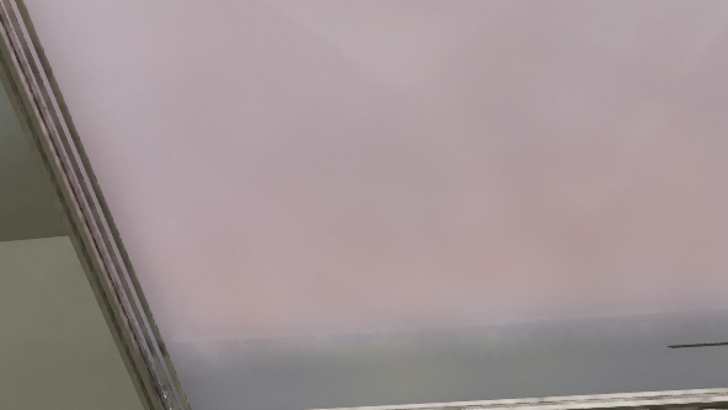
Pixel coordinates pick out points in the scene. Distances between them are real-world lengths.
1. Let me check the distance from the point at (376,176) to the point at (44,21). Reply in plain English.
Approximately 0.50m.
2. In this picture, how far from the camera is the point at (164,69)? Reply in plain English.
It's about 1.90m away.
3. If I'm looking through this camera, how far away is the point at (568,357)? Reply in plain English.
That's 2.16m.
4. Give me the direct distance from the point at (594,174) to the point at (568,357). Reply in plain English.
approx 0.37m
